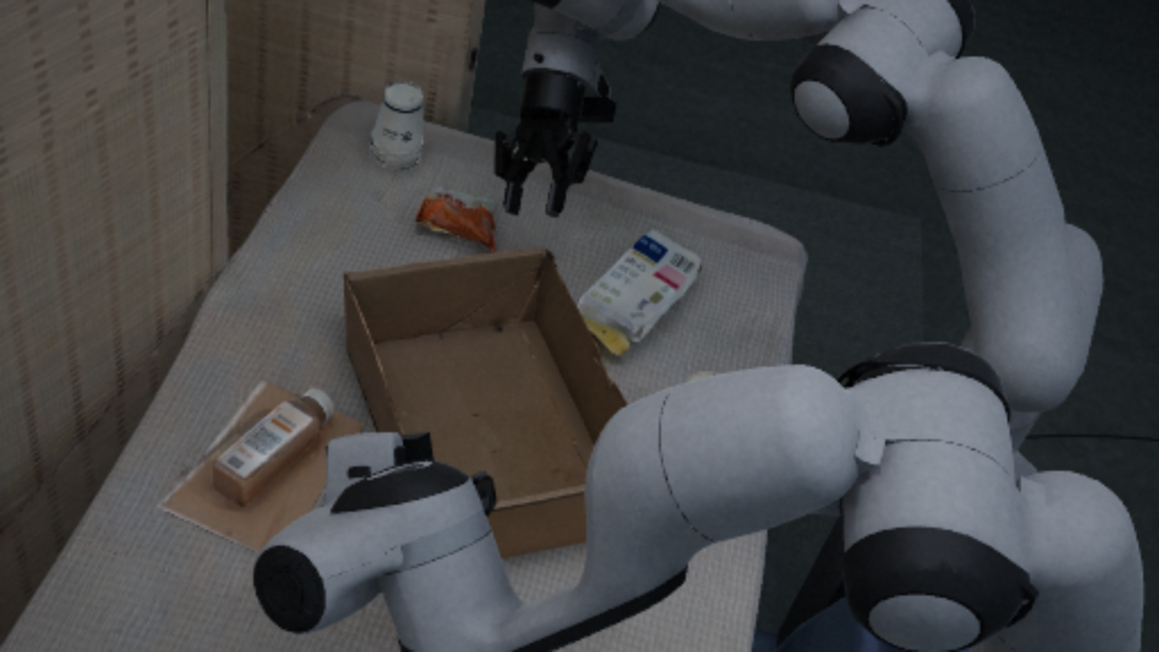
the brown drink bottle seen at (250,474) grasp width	6 cm
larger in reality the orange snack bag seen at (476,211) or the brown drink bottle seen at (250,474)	the brown drink bottle
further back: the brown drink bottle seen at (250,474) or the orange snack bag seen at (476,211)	the orange snack bag
